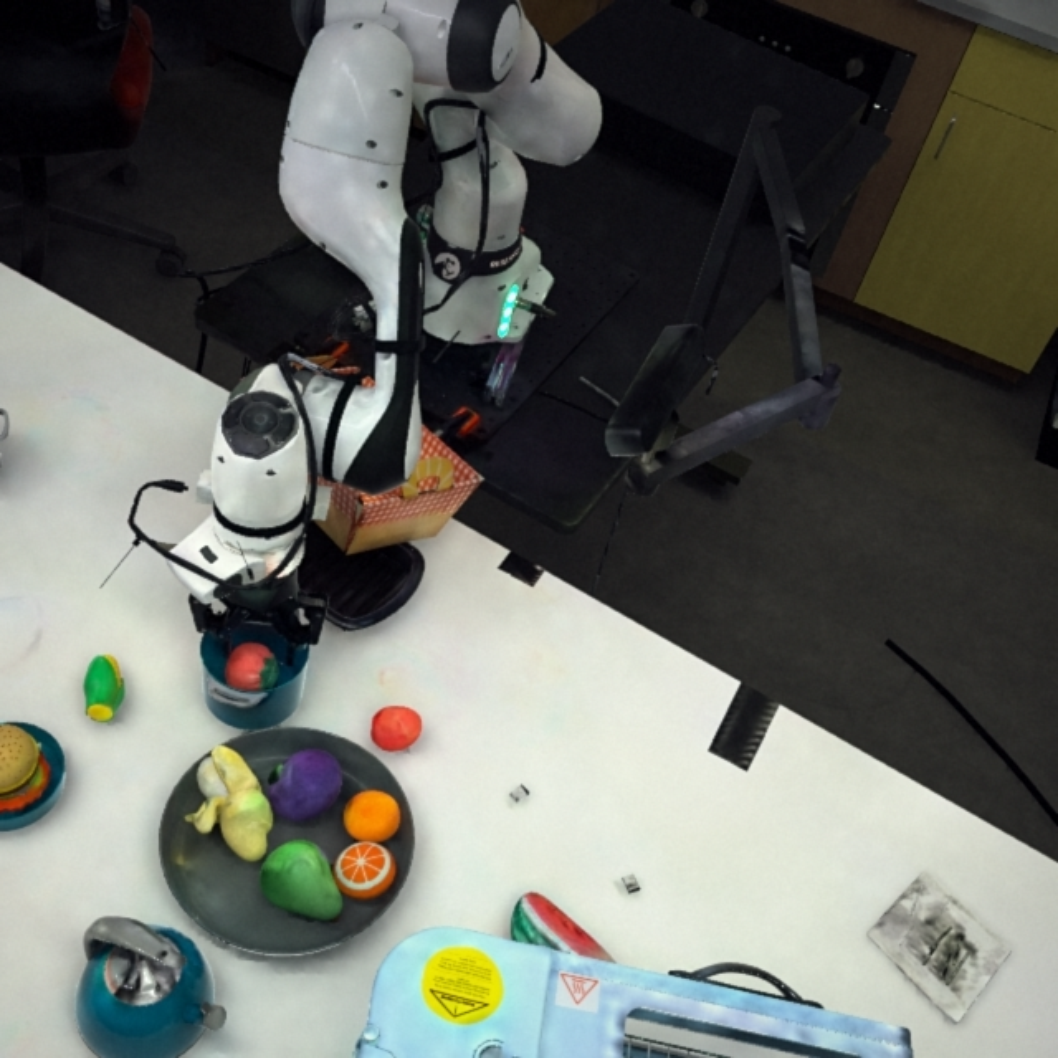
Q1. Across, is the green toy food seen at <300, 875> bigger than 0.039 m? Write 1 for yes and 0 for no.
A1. 1

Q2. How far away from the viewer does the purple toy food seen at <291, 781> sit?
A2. 1.4 m.

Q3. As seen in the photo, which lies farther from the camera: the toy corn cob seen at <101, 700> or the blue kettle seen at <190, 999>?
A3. The toy corn cob.

